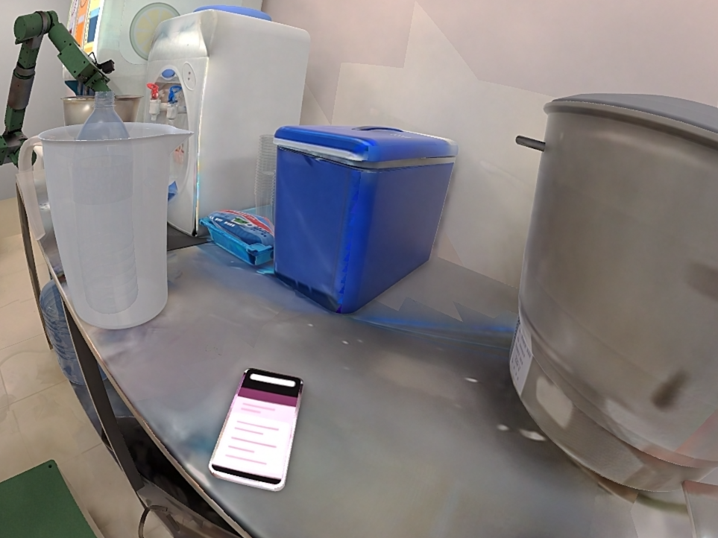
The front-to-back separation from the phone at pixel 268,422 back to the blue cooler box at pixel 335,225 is 173 mm.
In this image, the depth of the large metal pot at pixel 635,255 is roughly 234 mm.
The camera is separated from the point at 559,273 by 326 mm.
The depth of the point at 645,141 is 211 mm.
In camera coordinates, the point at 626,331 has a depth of 248 mm.
